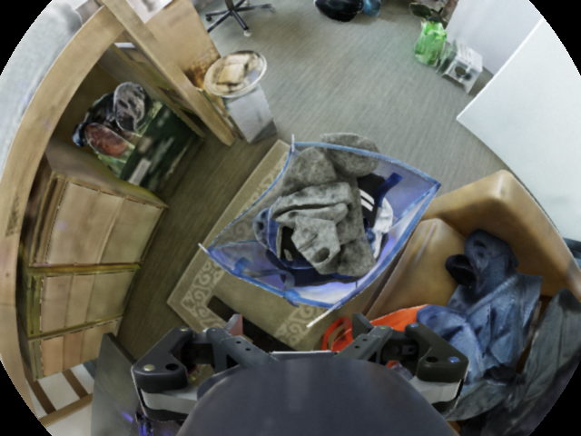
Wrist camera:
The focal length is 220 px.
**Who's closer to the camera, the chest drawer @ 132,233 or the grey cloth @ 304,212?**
grey cloth

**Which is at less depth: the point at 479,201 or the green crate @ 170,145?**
point at 479,201

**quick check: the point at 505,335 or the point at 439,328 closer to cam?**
point at 505,335

